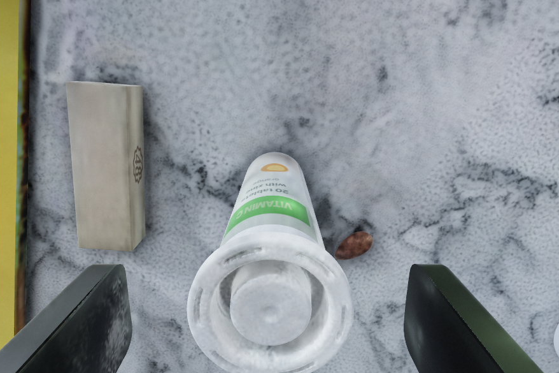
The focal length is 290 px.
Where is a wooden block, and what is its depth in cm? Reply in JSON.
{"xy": [120, 117], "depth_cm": 12.1}
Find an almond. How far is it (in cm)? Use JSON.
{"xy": [356, 245], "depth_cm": 14.2}
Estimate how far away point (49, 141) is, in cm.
13.9
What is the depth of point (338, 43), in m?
0.13
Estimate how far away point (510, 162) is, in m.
0.14
